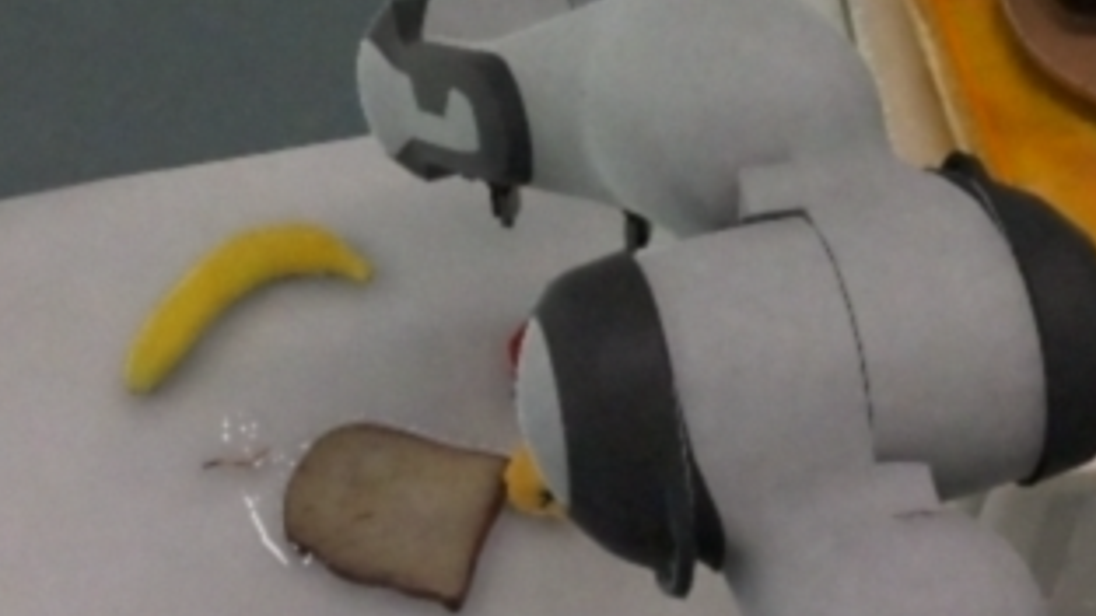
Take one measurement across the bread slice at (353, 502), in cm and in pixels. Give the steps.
Real span ~ 12.1 cm
Endpoints: (330, 580), (379, 417)
Span in pixels = sqrt((379 - 330)**2 + (580 - 417)**2) = 170 px
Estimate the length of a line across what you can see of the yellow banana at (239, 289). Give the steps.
Real span ~ 16.5 cm
Endpoints: (136, 340), (340, 241)
Span in pixels = sqrt((340 - 136)**2 + (340 - 241)**2) = 227 px
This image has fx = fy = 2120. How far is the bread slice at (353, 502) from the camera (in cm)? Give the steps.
Depth = focal length * real span / span in pixels = 2120 * 12.1 / 170 = 150.9 cm
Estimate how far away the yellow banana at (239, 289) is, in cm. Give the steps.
Depth = focal length * real span / span in pixels = 2120 * 16.5 / 227 = 154.1 cm
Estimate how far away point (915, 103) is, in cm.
123.5
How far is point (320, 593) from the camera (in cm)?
139.1
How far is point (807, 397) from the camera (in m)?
0.71
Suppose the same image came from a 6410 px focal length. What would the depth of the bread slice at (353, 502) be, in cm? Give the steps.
Depth = focal length * real span / span in pixels = 6410 * 12.1 / 170 = 456.2 cm
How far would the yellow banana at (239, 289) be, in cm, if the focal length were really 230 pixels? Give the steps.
Depth = focal length * real span / span in pixels = 230 * 16.5 / 227 = 16.7 cm
